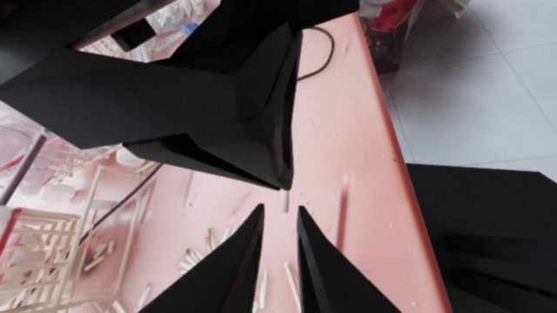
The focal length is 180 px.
I want to know how far the thin dark stick at 23,166 is from the long white stick at 294,284. Roughly is fine. Spell it out.
ten inches

Could you estimate how far the long white stick at 294,284 is from the camera? Roughly is fine. Spell it out.
seven inches

What is the distance between the camera and the thin dark stick at 23,166? Roughly is fine. Spell it out.
six inches

What's the camera's distance to the point at 462,229? Roughly is fine. Spell it out.
twenty-three inches

Determine whether the point at 36,162 is located at a distance greater than 17 inches from the camera.
no

What depth would a depth sensor at the camera report for the point at 497,283? Roughly is fine. Spell it out.
sixteen inches

